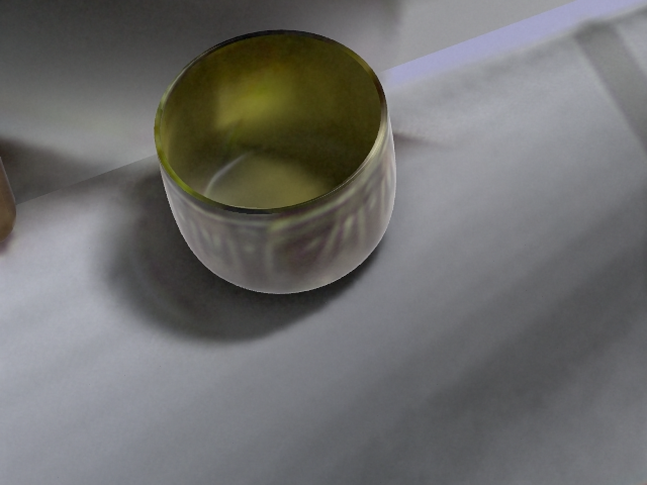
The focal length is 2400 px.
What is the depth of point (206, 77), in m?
0.55
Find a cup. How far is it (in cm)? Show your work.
Pixel: (311, 183)
Endpoints: (252, 32), (304, 290)
Apparent size = √((304 - 252)² + (290 - 32)²) = 263 px
Real size ≈ 6.1 cm
Distance from the camera = focal length · real size / apparent size = 2400 · 6.1 / 263 = 55.7 cm
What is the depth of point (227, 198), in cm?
56.7
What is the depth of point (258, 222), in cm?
52.3
